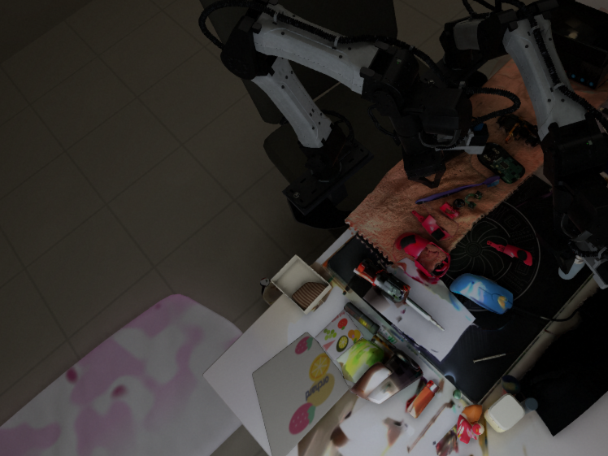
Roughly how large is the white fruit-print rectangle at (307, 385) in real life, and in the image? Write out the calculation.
True size ≈ 16.5 cm
Endpoints: (263, 420), (334, 364)
Apparent size = √((334 − 263)² + (420 − 364)²) = 90 px
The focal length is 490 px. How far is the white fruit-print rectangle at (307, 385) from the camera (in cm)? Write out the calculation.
Depth = focal length × true size ÷ apparent size = 490 × 16.5 ÷ 90 = 89.8 cm
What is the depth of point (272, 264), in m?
1.811
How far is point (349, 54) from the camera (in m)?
0.702
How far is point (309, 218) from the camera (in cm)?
119.7
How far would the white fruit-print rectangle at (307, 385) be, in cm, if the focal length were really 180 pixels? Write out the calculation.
Depth = focal length × true size ÷ apparent size = 180 × 16.5 ÷ 90 = 33.0 cm
